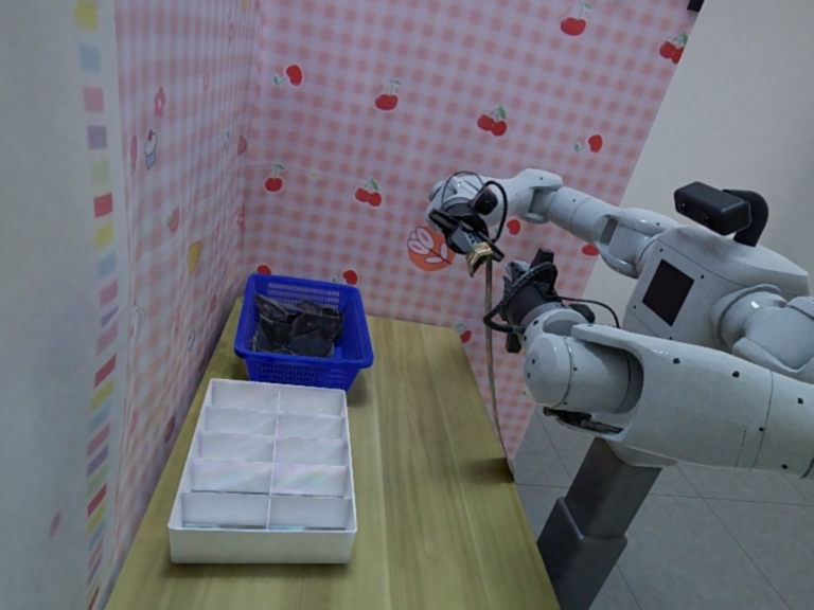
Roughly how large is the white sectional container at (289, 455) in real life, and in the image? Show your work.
Actual span ≈ 24.8 cm
Edge pixels: (183, 470), (351, 470)
Apparent span = 351 − 183 = 168 px
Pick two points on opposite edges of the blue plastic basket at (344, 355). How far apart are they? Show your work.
Actual span ≈ 27.1 cm
Edge pixels: (237, 325), (370, 340)
Apparent span = √((370 − 237)² + (340 − 325)²) = 134 px
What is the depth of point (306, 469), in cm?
80.9
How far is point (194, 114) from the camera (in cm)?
69.6
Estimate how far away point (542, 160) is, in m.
1.28
